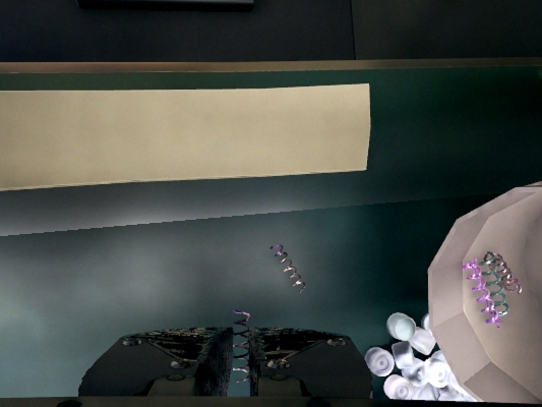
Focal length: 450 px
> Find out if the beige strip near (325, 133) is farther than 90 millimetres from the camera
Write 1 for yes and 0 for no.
1
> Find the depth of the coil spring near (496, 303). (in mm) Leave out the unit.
170
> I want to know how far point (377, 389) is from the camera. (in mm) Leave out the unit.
229
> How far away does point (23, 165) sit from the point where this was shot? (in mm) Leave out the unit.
183
